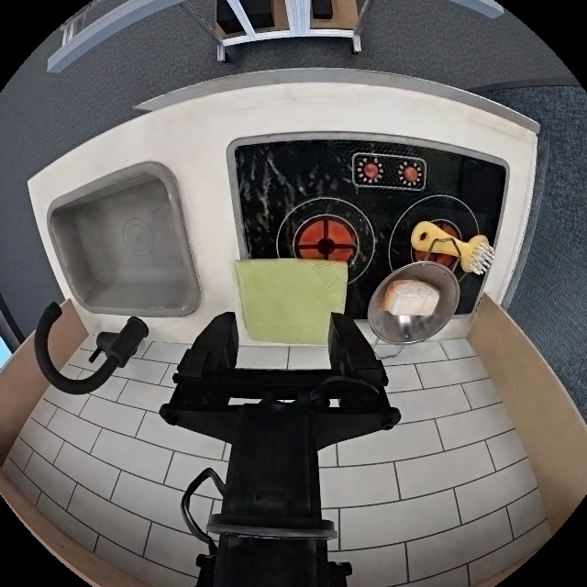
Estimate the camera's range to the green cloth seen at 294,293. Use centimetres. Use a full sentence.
Seen from the camera, the green cloth seen at 294,293 lies at a depth of 24.4 cm.
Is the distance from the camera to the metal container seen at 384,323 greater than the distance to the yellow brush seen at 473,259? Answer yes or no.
yes
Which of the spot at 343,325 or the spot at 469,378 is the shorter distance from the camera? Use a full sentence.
Out of the spot at 343,325 and the spot at 469,378, closest to the camera is the spot at 343,325.
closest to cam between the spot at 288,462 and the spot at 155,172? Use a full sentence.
Between the spot at 288,462 and the spot at 155,172, the one that comes first in depth is the spot at 288,462.
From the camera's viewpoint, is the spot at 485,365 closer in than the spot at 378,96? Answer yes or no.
no
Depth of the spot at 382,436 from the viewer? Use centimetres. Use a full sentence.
The spot at 382,436 has a depth from the camera of 18.5 cm.
